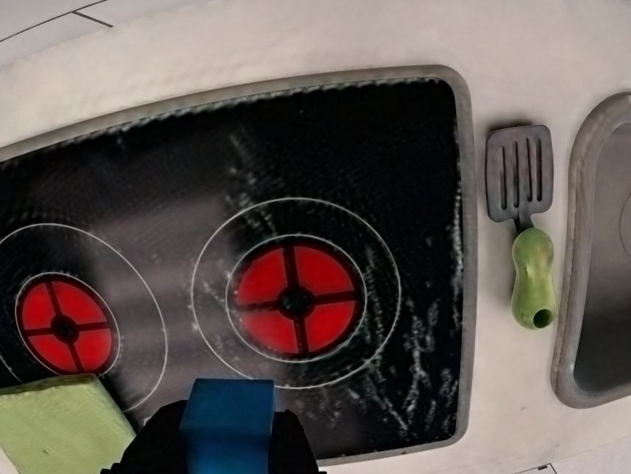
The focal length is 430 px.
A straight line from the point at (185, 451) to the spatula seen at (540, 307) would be 15 cm long.
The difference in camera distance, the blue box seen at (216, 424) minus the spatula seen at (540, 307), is -5 cm.
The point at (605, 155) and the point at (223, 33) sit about 24 cm from each other.
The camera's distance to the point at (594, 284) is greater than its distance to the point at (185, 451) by 14 cm.
